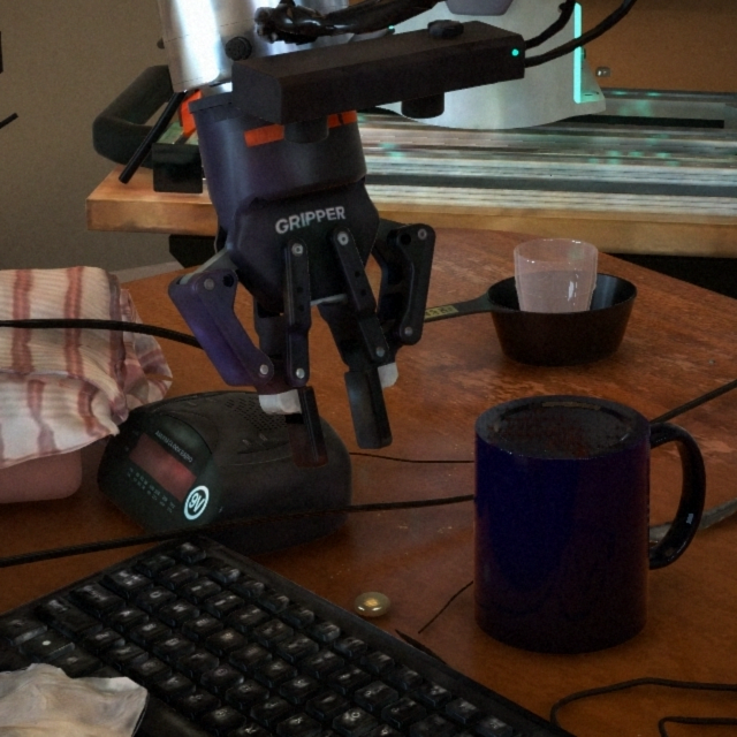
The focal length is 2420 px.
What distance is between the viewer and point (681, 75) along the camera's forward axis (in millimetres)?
2235

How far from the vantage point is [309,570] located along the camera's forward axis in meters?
1.20

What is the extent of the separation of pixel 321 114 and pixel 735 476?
1.268 ft

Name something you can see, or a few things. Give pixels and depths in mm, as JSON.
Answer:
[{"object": "long black cable", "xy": [42, 555], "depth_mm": 1139}, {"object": "dark blue mug", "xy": [530, 493], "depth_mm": 1084}, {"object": "usb cable", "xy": [688, 684], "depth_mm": 1069}, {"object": "small shiny ball", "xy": [375, 607], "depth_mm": 1146}, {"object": "black measuring cup", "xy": [527, 340], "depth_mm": 1455}]

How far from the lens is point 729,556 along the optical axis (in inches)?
47.50

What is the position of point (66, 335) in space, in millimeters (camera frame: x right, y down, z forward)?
(-166, -18, 1335)

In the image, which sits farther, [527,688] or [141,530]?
[141,530]

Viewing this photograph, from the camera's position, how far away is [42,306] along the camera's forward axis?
4.416 ft

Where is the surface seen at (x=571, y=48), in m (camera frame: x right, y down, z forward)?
(0.094, -0.148, 1.126)

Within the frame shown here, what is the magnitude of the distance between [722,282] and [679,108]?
22.9 cm

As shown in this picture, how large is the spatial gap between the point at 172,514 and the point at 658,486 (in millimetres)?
263

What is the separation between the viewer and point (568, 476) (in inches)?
42.41

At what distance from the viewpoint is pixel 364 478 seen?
1309 millimetres

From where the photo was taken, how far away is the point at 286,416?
114.1cm

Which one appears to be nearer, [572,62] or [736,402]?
[736,402]

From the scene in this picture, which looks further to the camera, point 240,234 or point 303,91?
point 240,234

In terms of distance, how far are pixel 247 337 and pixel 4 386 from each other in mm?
205

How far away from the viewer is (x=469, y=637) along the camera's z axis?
44.41 inches
